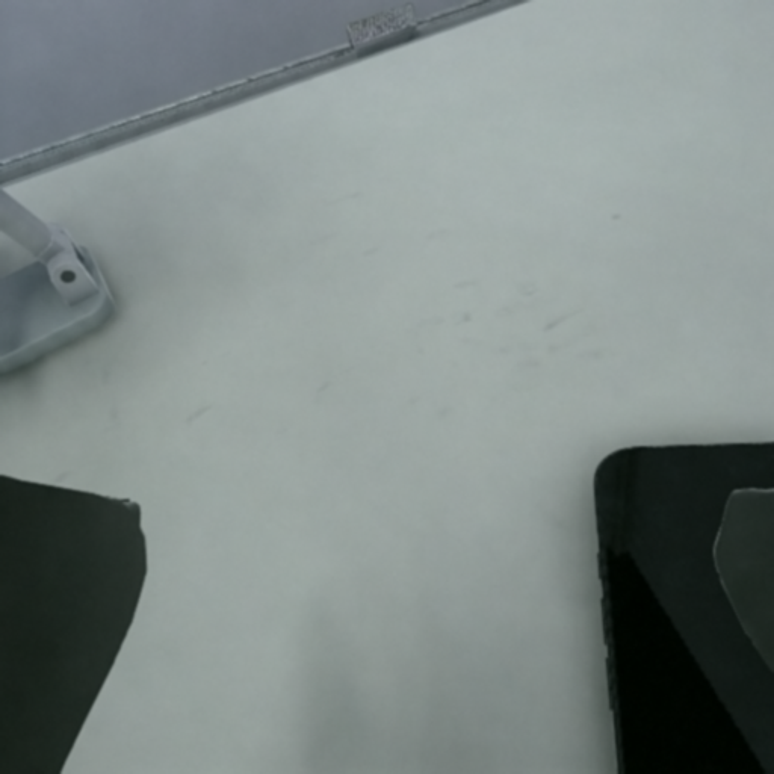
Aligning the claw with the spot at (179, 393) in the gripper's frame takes 8 centimetres left and 7 centimetres down.
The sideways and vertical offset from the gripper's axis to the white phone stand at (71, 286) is 14 centimetres left and 4 centimetres down.
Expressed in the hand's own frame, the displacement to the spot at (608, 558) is 5 centimetres right, 6 centimetres down and 5 centimetres forward.
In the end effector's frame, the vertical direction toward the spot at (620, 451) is down.
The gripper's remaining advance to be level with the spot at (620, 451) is 8 centimetres.
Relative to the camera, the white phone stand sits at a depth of 29 centimetres.
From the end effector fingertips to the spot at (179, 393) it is 18 centimetres.
